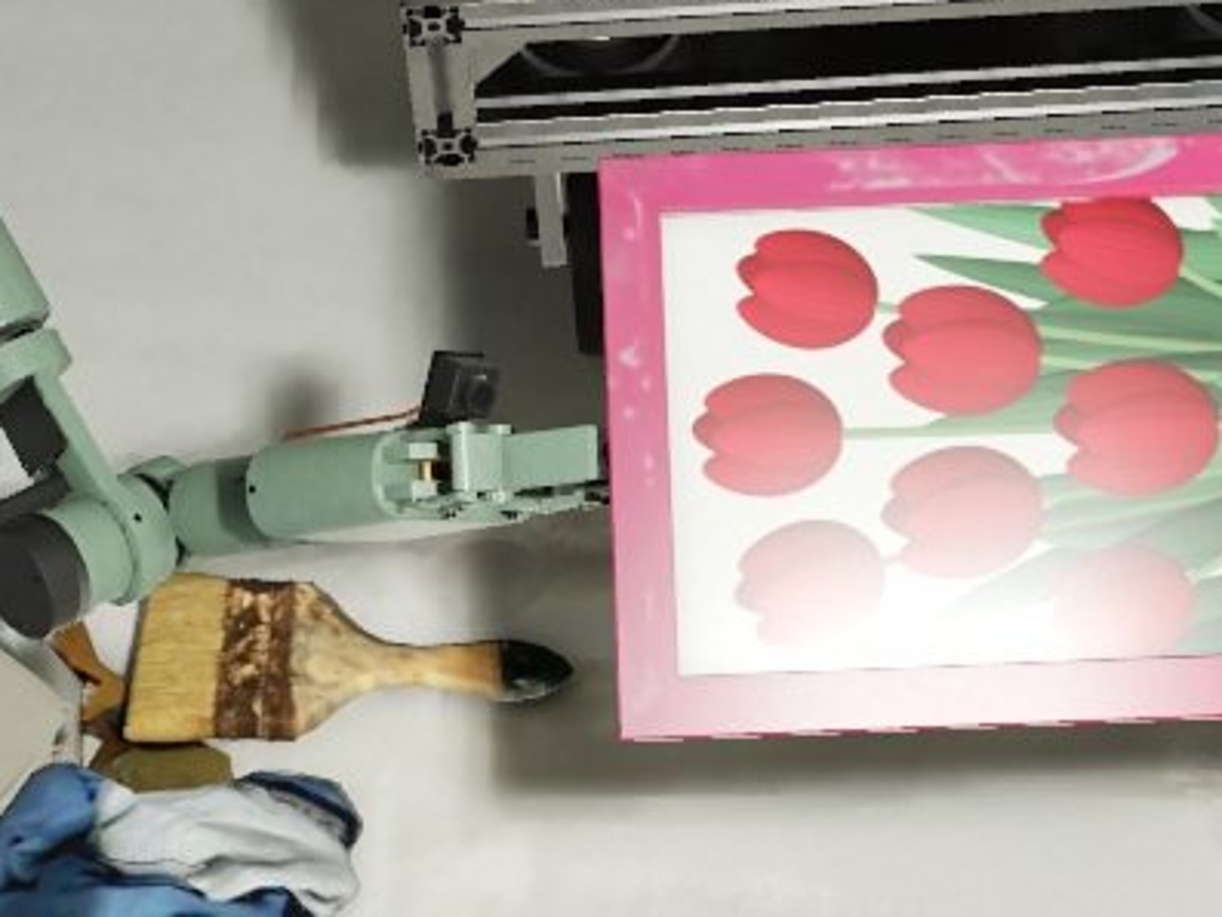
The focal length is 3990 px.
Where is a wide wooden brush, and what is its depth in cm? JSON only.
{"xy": [244, 656], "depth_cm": 208.8}
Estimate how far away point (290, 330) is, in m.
2.264
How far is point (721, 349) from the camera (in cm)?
168.0
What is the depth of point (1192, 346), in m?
1.679
